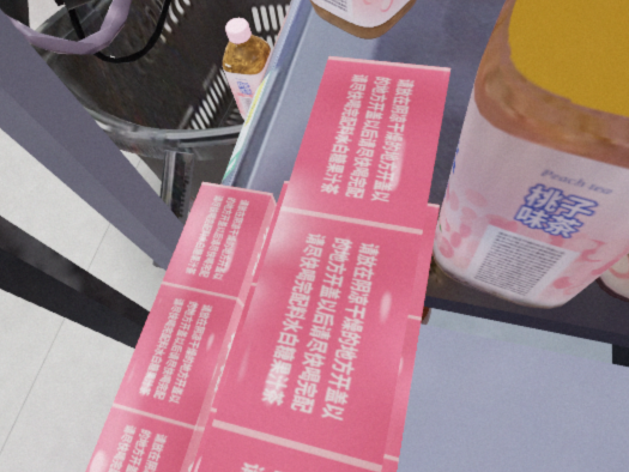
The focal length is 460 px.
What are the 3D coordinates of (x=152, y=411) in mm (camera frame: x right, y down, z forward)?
(-65, 71, 187)

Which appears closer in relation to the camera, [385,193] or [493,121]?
[385,193]

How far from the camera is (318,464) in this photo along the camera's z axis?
0.310 feet

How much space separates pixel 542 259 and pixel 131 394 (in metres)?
0.186

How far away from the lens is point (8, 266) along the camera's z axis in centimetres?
43.9

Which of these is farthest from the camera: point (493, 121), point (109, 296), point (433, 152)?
point (109, 296)

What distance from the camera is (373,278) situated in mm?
110

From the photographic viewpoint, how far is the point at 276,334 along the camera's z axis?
0.352ft

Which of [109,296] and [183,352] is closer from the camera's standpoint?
[183,352]

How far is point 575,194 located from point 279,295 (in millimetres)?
113

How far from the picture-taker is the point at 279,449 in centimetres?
9.6

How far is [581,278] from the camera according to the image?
0.210m

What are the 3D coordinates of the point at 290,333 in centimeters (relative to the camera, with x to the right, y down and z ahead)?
(-0.5, 2.3, 10.7)

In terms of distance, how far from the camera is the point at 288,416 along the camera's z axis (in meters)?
0.099

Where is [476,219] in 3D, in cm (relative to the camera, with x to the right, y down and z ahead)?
(7.1, -0.7, 20.2)

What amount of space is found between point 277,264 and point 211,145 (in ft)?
1.358

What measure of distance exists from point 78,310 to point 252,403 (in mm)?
531

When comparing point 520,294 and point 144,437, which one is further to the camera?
point 520,294

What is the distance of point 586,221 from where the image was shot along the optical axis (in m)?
0.169

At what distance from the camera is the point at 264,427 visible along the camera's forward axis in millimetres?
99

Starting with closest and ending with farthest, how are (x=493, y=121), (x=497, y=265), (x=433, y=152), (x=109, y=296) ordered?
(x=433, y=152), (x=493, y=121), (x=497, y=265), (x=109, y=296)

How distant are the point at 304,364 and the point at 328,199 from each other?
4.3cm

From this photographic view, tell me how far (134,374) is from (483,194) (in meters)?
0.162
